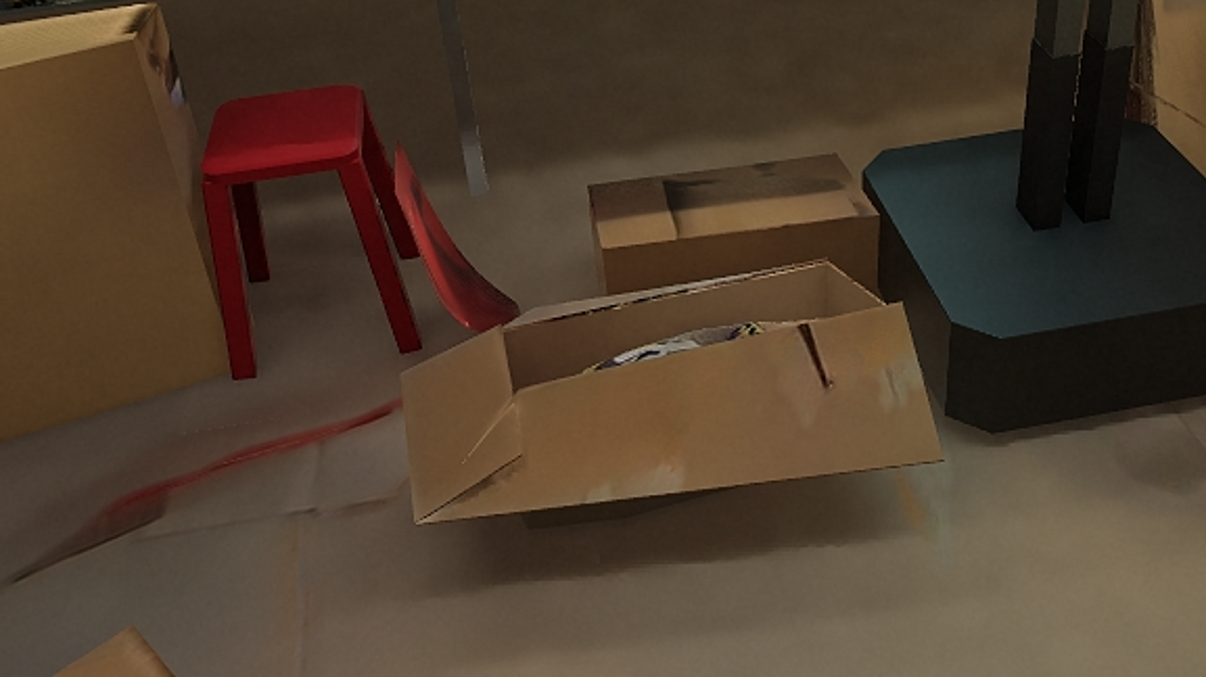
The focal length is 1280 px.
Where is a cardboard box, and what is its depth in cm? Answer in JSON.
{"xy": [847, 366], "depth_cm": 207.1}
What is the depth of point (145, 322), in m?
2.360
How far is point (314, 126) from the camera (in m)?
2.381
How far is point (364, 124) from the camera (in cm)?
253.8
